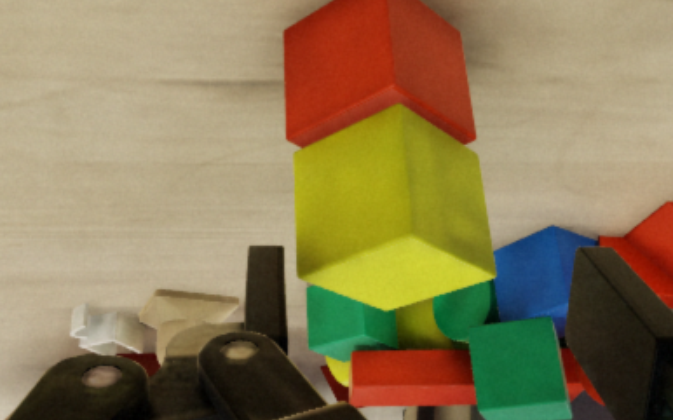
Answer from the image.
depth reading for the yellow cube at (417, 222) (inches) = 6.1
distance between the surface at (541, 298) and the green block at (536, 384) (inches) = 1.1
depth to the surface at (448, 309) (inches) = 12.6
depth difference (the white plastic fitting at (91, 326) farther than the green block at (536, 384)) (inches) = 2.9
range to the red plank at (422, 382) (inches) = 12.5
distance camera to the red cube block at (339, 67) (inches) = 6.8
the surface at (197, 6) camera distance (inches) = 7.1
